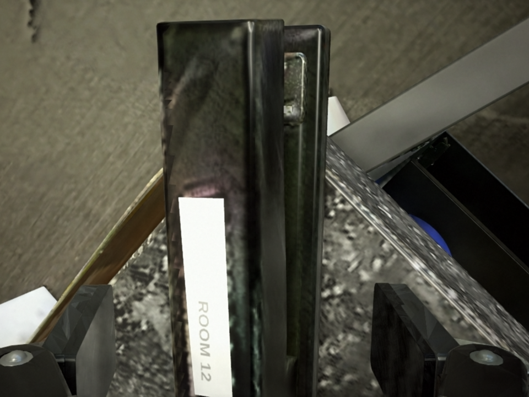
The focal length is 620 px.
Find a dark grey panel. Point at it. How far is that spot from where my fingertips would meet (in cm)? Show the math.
Where the fingertips would meet: at (243, 317), depth ≈ 14.7 cm
Dark grey panel: at (379, 141), depth ≈ 22.8 cm
Ahead = object depth - fingertip depth = 22.8 - 14.7 = 8.1 cm
Right of the fingertips ≈ 5.3 cm
Down from the fingertips ≈ -4.9 cm
Straight-line distance = sqrt(ahead^2 + right^2 + down^2) = sqrt(8.1^2 + 5.3^2 + (-4.9)^2) = 10.8 cm
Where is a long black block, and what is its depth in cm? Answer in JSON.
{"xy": [248, 340], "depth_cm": 16.3}
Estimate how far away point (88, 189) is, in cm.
129.1
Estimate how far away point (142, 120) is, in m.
1.215
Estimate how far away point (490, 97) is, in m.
0.211
